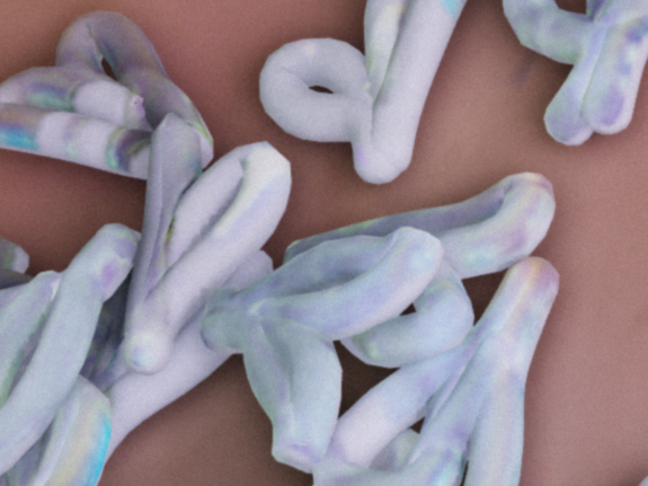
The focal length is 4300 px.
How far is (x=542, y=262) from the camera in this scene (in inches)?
20.23

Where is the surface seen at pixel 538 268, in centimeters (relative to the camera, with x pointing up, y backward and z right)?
(-0.3, -51.3, 2.6)

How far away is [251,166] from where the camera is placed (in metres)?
0.544

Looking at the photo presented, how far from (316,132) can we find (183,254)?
0.024 m

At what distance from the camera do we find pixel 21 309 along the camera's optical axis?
0.544 metres

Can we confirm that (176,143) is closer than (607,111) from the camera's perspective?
No

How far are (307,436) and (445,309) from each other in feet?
0.073

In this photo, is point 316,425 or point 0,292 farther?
point 0,292

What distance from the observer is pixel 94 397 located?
0.537 m

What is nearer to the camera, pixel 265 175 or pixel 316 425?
pixel 316 425

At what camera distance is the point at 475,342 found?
0.509m

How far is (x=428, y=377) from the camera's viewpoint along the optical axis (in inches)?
20.01

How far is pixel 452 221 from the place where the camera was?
52.5 centimetres

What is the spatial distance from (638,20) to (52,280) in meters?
0.082

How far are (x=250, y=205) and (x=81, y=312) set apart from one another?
0.025 meters

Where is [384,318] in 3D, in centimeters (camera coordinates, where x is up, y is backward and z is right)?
(-0.9, -51.1, 0.7)

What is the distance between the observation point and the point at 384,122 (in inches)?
21.30

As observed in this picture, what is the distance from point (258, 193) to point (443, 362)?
0.045m

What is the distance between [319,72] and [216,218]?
24 millimetres

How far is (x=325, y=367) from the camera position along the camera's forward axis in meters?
0.511

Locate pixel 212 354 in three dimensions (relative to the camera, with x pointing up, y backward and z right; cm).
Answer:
(-1.4, -53.9, -1.4)
